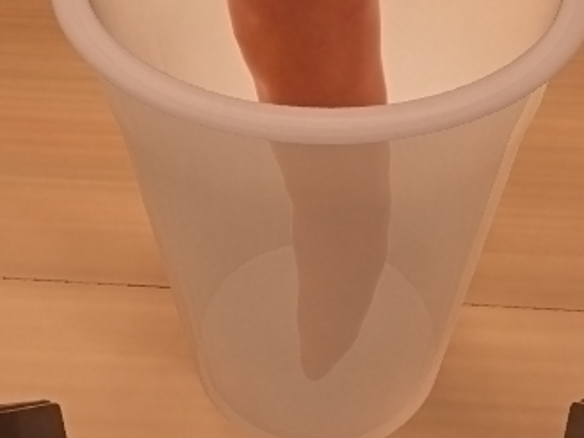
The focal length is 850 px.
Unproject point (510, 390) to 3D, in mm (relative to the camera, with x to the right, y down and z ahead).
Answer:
(56, 44, 221)

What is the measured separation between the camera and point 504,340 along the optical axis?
231mm

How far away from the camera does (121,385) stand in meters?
0.22

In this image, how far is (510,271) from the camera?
0.25 meters

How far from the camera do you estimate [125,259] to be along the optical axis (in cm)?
25.1

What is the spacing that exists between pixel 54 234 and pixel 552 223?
15.0 cm

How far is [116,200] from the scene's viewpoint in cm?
26.6

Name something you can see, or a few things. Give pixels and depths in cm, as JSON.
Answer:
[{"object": "white tub", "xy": [314, 255], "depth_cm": 14.0}]

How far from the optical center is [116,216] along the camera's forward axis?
0.860 ft

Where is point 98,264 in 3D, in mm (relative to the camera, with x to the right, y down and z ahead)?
(-56, 13, 250)

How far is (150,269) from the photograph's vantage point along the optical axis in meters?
0.25

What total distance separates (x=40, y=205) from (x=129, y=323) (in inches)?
2.14

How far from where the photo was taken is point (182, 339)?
0.23 metres

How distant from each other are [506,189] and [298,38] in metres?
0.13

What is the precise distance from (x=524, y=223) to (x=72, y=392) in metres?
0.14
